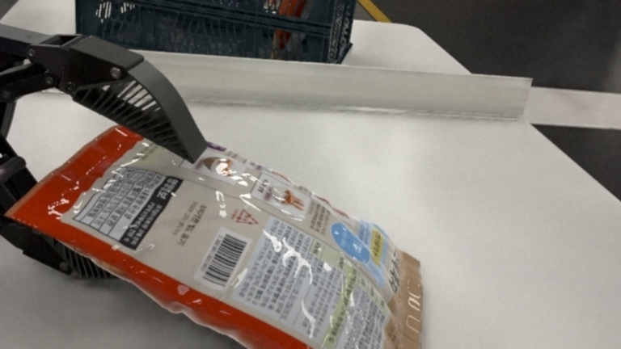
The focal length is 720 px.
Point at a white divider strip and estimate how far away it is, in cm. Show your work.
Pixel: (451, 100)
Edges: (327, 108), (330, 63)
Span in the image = √((330 - 327)² + (108 - 63)²) = 45 px
Physical span ≈ 4.7 cm
Depth = focal length · physical span / span in the image = 720 · 4.7 / 45 = 75.2 cm
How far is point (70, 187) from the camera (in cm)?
35.3
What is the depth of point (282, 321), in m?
0.334
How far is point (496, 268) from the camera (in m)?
0.492
